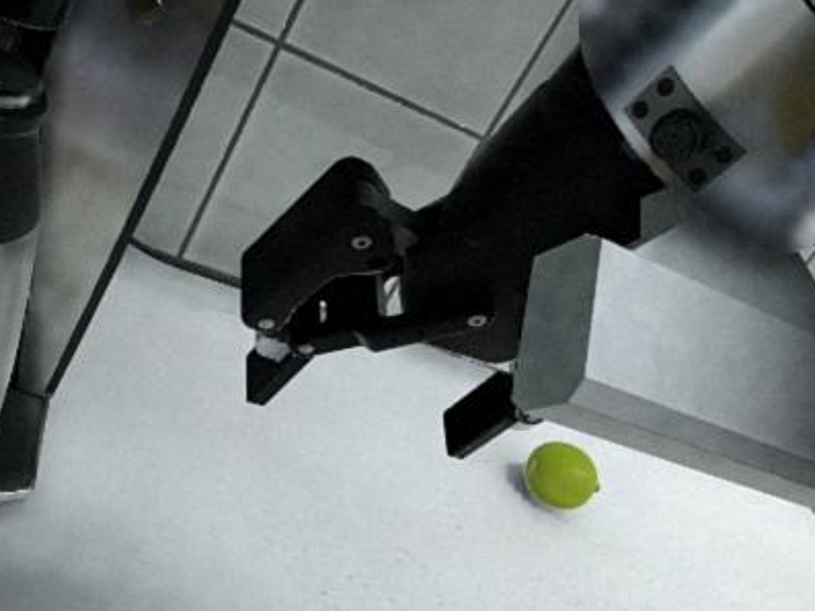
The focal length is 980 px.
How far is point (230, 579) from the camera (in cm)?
57.1
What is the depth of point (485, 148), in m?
0.283
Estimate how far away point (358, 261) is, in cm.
28.6
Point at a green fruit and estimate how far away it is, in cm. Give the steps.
Location: (549, 480)
Edge pixels: (534, 449), (587, 502)
Span in pixels = √((587 − 534)² + (502 − 449)²) = 75 px
True span ≈ 6.1 cm
Distance from the camera = focal length × true span / span in pixels = 980 × 6.1 / 75 = 79.7 cm
